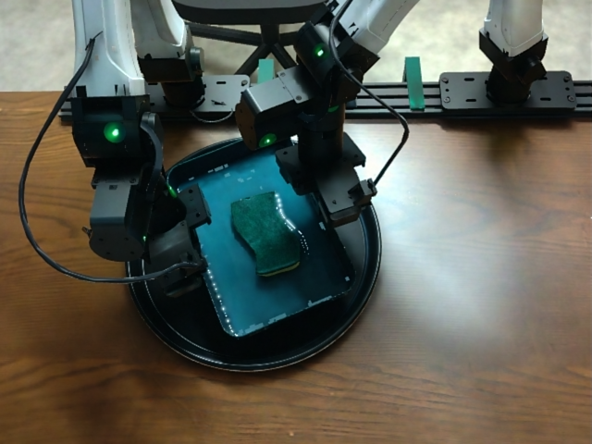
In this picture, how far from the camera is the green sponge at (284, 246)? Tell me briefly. The depth of the green sponge at (284, 246) is 87.7 cm.
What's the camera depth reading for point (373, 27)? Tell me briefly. The distance from the camera to point (373, 27) is 66.5 cm.
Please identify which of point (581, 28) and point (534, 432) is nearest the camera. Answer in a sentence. Point (581, 28) and point (534, 432) differ in depth, and the closer of them is point (534, 432).
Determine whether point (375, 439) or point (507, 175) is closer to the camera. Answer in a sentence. For point (375, 439) versus point (507, 175), closer to the camera is point (375, 439).
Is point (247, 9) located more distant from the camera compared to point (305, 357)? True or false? true
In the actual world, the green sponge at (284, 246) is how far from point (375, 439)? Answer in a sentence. In the real scene, the green sponge at (284, 246) and point (375, 439) are separated by 27.1 cm, point to point.
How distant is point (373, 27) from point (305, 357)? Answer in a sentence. A straight line from point (305, 357) to point (373, 27) would be 41.9 cm long.
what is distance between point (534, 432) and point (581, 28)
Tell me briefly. From point (534, 432) to point (581, 28) it is 161.0 cm.
